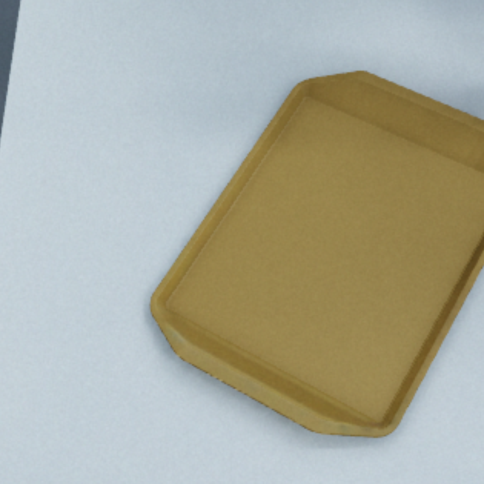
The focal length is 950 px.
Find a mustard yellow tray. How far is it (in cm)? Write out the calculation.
Pixel: (369, 215)
Opposite edges: (227, 184), (460, 309)
Size in pixels = √((460 - 227)² + (309 - 184)²) = 264 px
Actual size ≈ 31.2 cm
Depth = focal length · actual size / size in pixels = 950 · 31.2 / 264 = 112.3 cm
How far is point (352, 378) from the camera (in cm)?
104.8
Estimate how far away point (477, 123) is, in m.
1.155
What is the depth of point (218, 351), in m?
1.059
